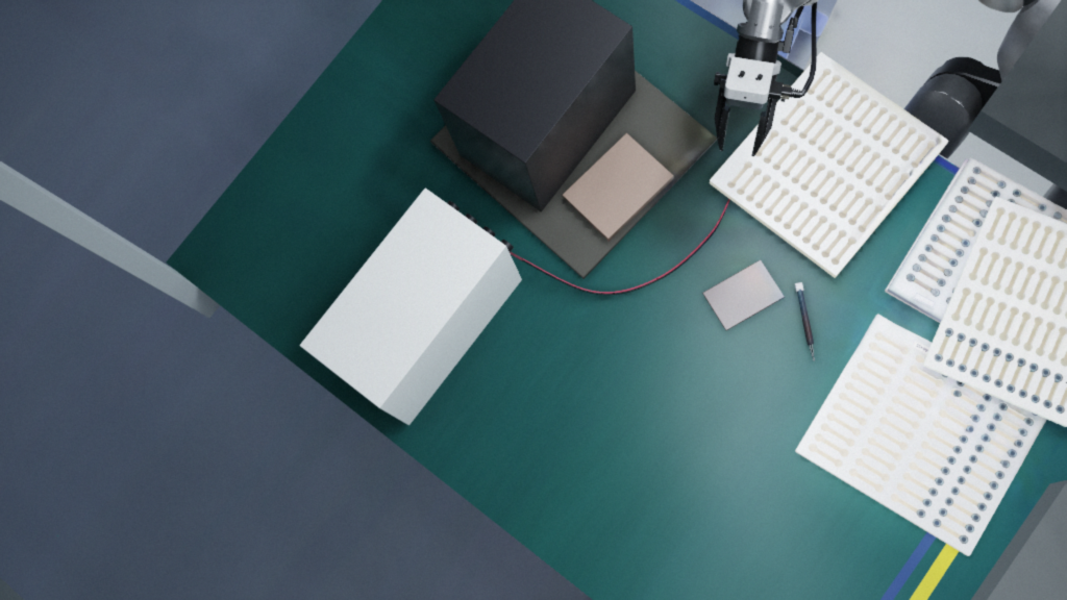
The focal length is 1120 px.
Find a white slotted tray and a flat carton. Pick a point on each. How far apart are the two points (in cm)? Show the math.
White slotted tray: at (884, 421), depth ≈ 143.7 cm
Flat carton: at (618, 184), depth ≈ 152.8 cm
Gap in the image plane ≈ 45.7 cm
Depth gap = 152.8 − 143.7 = 9.1 cm
Straight-line distance = √(gap in the image plane² + depth gap²) = √(45.7² + 9.1²) = 46.6 cm
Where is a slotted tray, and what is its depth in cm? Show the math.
Pixel: (817, 166)
Edge pixels: (771, 230), (883, 95)
Size in pixels = √((883 − 771)² + (230 − 95)²) = 175 px
True size ≈ 24.5 cm
Distance from the camera = focal length × true size ÷ size in pixels = 1120 × 24.5 ÷ 175 = 156.8 cm
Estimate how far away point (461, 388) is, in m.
1.509
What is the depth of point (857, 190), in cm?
150.0
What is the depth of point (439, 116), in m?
1.605
